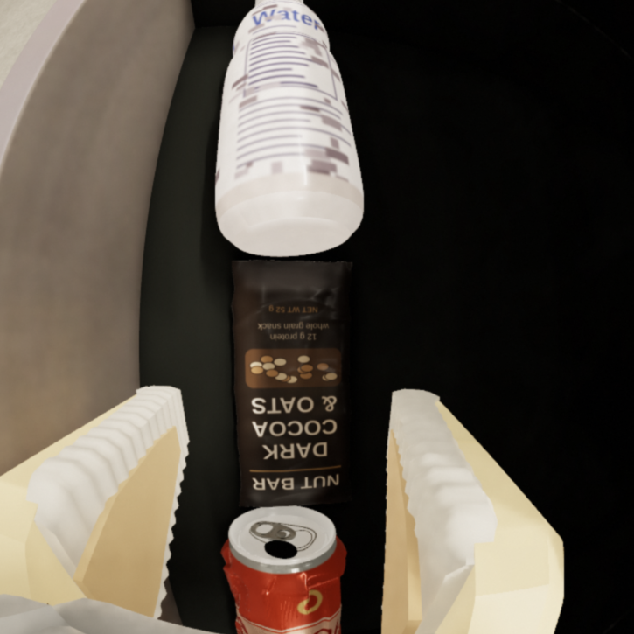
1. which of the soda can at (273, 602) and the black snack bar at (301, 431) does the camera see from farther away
the black snack bar
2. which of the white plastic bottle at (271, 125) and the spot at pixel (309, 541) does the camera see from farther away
the spot at pixel (309, 541)
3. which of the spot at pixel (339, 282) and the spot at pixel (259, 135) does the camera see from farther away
the spot at pixel (339, 282)
